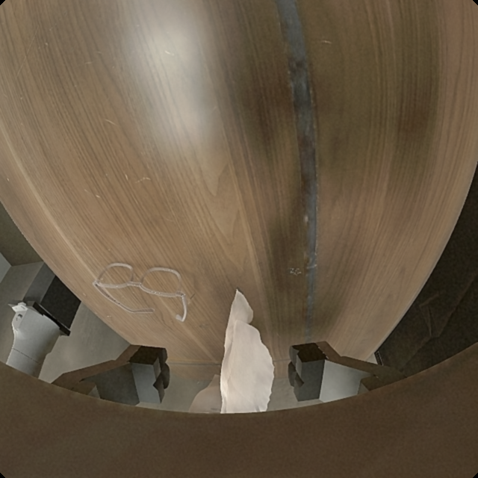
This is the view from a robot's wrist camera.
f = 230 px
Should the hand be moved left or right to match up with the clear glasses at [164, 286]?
left

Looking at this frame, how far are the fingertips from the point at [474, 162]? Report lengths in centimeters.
37.7 centimeters

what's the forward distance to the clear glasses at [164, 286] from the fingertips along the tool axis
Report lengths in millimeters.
218 millimeters

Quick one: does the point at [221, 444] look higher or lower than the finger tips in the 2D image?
lower

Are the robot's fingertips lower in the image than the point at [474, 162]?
yes

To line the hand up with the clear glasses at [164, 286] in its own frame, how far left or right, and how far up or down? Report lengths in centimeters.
8.8 centimeters to the left, 1.4 centimeters down

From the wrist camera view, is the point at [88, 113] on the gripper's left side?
yes

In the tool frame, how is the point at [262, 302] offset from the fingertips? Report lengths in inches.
2.2 inches to the right, 2.3 inches down, 11.7 inches forward

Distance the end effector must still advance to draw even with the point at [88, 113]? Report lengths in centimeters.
9.5 centimeters

